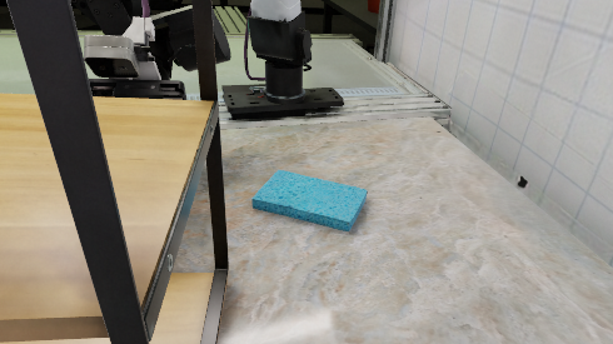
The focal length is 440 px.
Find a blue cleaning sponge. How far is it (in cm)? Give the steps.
Location: (345, 207)
Edges: (261, 186), (359, 211)
Size in the image = sqrt((359 - 261)**2 + (211 - 186)**2) = 101 px
True size ~ 12.3 cm
Distance from the camera = focal length * true size / size in the image = 440 * 12.3 / 101 = 53.6 cm
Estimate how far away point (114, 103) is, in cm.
29.6
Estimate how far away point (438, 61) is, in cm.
87.0
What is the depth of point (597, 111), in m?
0.550
